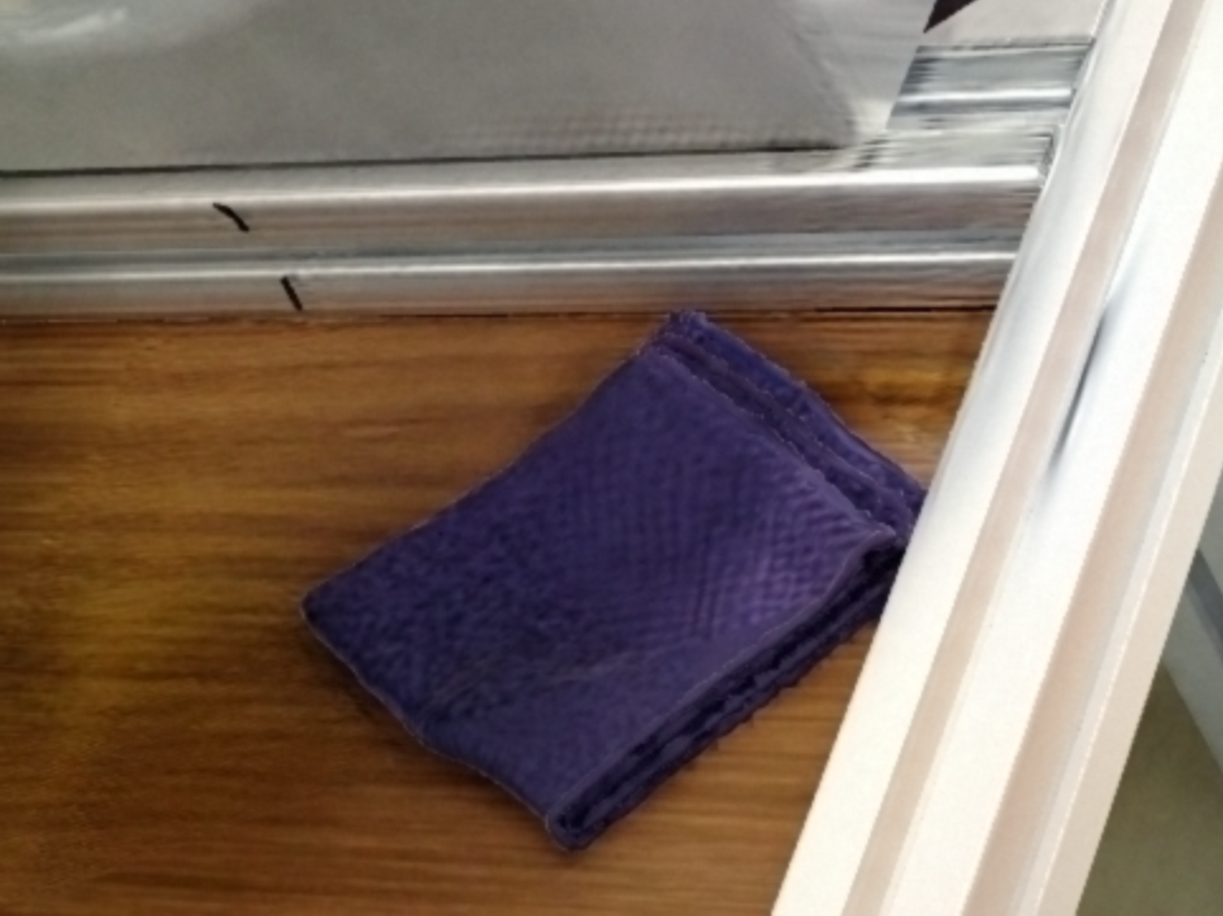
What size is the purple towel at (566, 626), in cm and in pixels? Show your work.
True span ≈ 10.9 cm
Opposite edges: (419, 742), (836, 416)
Apparent span = √((836 − 419)² + (742 − 416)²) = 529 px
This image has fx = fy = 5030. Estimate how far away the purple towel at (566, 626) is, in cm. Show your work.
Depth = focal length × true span / apparent span = 5030 × 10.9 / 529 = 103.6 cm
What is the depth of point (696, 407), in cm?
105.0
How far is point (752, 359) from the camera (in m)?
1.055
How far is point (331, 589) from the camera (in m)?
1.056
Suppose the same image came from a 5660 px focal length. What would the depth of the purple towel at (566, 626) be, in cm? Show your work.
Depth = focal length × true span / apparent span = 5660 × 10.9 / 529 = 116.6 cm
